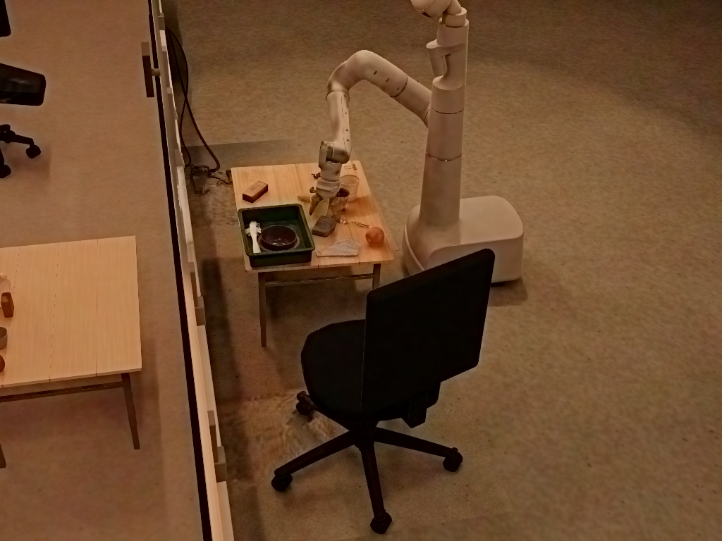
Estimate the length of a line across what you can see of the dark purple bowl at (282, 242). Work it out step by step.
Actual size ~ 14.2 cm
Opposite edges: (260, 238), (296, 238)
Apparent size = 296 - 260 = 36 px
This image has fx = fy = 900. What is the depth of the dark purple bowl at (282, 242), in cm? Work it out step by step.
Distance from the camera = focal length * actual size / apparent size = 900 * 14.2 / 36 = 355.0 cm
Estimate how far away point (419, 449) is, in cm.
320.7
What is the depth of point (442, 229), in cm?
397.1
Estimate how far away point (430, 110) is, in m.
3.697
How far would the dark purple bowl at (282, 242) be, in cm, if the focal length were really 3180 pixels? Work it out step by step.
Distance from the camera = focal length * actual size / apparent size = 3180 * 14.2 / 36 = 1254.3 cm
